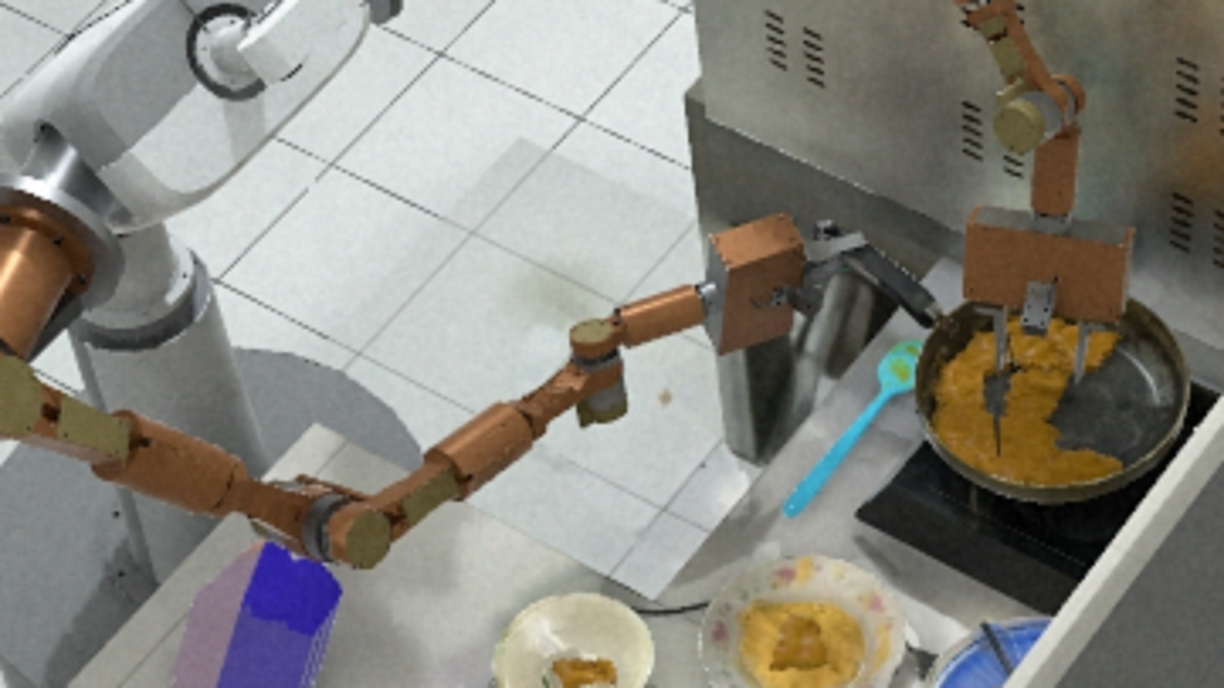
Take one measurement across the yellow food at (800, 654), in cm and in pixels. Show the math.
Real size ~ 12.4 cm
Opposite edges: (739, 654), (864, 654)
Size in the image = 864 - 739 = 125 px
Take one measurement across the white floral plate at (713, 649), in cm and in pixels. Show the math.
Real size ~ 20.4 cm
Opposite edges: (698, 640), (905, 640)
Size in the image = 905 - 698 = 207 px
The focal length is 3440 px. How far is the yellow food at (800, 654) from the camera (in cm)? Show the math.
Depth = focal length * real size / size in the image = 3440 * 12.4 / 125 = 341.2 cm
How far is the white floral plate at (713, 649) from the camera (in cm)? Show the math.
Depth = focal length * real size / size in the image = 3440 * 20.4 / 207 = 339.0 cm
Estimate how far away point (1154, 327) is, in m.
3.409
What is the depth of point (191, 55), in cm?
312.6
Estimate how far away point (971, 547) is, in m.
3.381
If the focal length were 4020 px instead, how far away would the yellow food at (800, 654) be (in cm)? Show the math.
Depth = focal length * real size / size in the image = 4020 * 12.4 / 125 = 398.8 cm
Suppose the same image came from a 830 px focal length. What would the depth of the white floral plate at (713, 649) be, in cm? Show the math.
Depth = focal length * real size / size in the image = 830 * 20.4 / 207 = 81.8 cm
